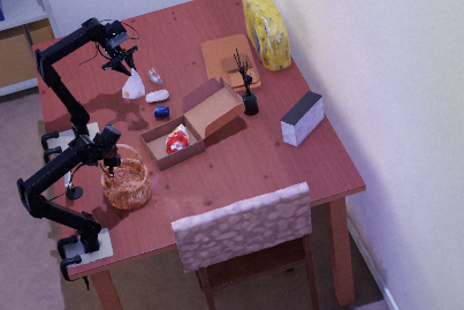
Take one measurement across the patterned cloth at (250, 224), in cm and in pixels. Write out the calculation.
Actual span ≈ 47.9 cm
Edge pixels: (177, 247), (309, 207)
Span in pixels = √((309 - 177)² + (247 - 207)²) = 138 px
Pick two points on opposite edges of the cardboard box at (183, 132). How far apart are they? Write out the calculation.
Actual span ≈ 43.0 cm
Edge pixels: (152, 159), (234, 90)
Span in pixels = √((234 - 152)² + (159 - 90)²) = 107 px
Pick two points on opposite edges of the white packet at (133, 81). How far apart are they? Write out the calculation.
Actual span ≈ 12.6 cm
Edge pixels: (133, 67), (133, 99)
Span in pixels = 99 - 67 = 32 px
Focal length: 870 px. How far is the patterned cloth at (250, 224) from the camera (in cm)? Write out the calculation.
Depth = focal length · actual span / span in pixels = 870 · 47.9 / 138 = 302.0 cm
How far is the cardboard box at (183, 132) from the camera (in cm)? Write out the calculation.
Depth = focal length · actual span / span in pixels = 870 · 43.0 / 107 = 349.6 cm
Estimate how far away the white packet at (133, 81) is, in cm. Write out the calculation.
Depth = focal length · actual span / span in pixels = 870 · 12.6 / 32 = 342.6 cm
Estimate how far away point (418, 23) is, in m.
2.360
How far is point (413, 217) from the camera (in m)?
2.929
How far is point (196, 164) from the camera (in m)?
3.362
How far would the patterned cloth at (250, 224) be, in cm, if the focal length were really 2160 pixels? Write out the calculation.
Depth = focal length · actual span / span in pixels = 2160 · 47.9 / 138 = 749.7 cm
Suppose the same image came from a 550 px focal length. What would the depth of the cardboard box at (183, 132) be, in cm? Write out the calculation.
Depth = focal length · actual span / span in pixels = 550 · 43.0 / 107 = 221.0 cm
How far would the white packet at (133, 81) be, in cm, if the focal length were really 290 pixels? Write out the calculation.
Depth = focal length · actual span / span in pixels = 290 · 12.6 / 32 = 114.2 cm
